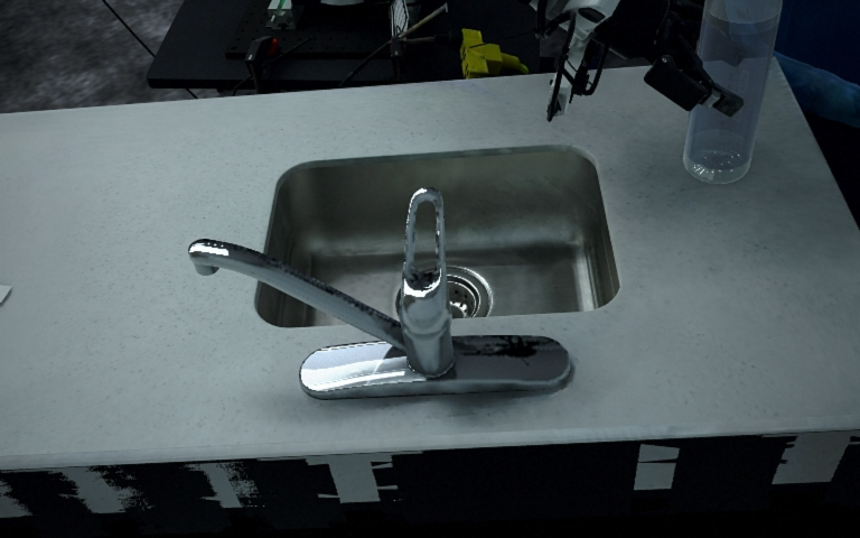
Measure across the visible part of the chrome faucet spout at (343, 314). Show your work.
True size ≈ 25.3 cm
Edge pixels: (188, 249), (452, 360)
Apparent size = sqrt((452 - 188)^2 + (360 - 249)^2) = 286 px
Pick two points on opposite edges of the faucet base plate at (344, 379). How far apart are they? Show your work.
True size ≈ 25.5 cm
Edge pixels: (299, 372), (569, 359)
Apparent size = sqrt((569 - 299)^2 + (372 - 359)^2) = 270 px
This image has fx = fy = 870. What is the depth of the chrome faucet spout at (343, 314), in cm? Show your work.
Distance from the camera = focal length * true size / apparent size = 870 * 25.3 / 286 = 77.0 cm
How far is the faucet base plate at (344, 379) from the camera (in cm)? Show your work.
Distance from the camera = focal length * true size / apparent size = 870 * 25.5 / 270 = 82.2 cm
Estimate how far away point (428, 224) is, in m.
1.149
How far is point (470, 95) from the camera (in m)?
1.128
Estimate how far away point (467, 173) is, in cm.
108.9
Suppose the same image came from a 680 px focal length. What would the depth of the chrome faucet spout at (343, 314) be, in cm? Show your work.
Distance from the camera = focal length * true size / apparent size = 680 * 25.3 / 286 = 60.2 cm
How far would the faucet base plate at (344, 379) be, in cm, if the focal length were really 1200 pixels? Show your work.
Distance from the camera = focal length * true size / apparent size = 1200 * 25.5 / 270 = 113.3 cm
